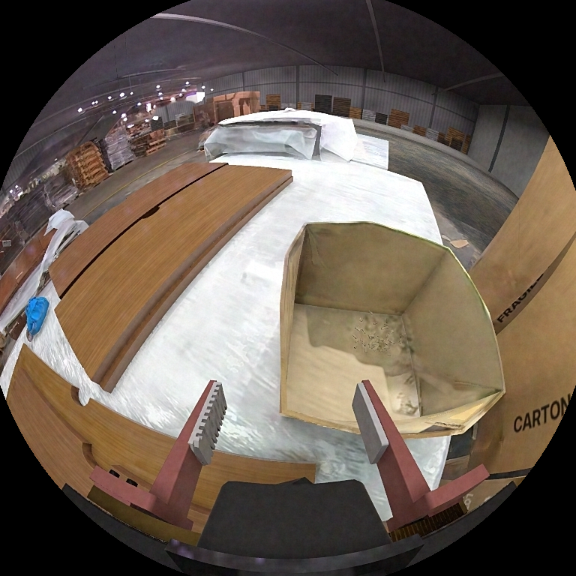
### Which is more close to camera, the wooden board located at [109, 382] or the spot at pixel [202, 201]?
the wooden board located at [109, 382]

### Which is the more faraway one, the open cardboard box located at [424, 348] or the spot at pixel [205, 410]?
the open cardboard box located at [424, 348]

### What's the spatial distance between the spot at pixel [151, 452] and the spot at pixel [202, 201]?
62.7 centimeters

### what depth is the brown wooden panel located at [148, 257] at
40.5 centimeters

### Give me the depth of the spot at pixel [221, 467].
18.9 centimeters

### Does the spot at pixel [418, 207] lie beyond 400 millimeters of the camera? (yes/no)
yes

